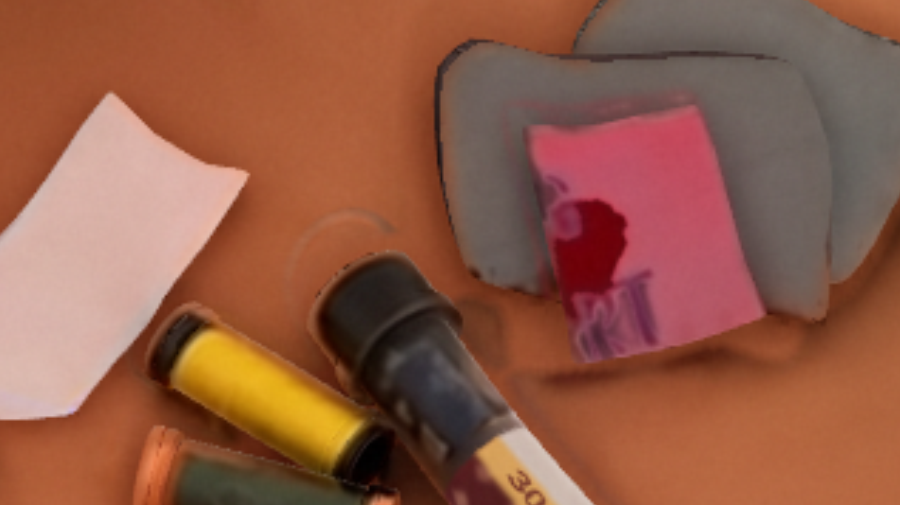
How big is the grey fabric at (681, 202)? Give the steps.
Real size ≈ 9.1 cm
Opposite edges: (446, 202), (831, 202)
Apparent size = 831 - 446 = 385 px
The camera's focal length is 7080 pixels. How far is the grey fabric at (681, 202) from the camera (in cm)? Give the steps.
Depth = focal length · real size / apparent size = 7080 · 9.1 / 385 = 167.3 cm
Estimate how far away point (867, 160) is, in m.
1.684
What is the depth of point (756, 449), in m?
1.658
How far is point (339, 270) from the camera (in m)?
1.653
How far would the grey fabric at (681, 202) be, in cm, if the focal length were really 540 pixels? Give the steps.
Depth = focal length · real size / apparent size = 540 · 9.1 / 385 = 12.8 cm
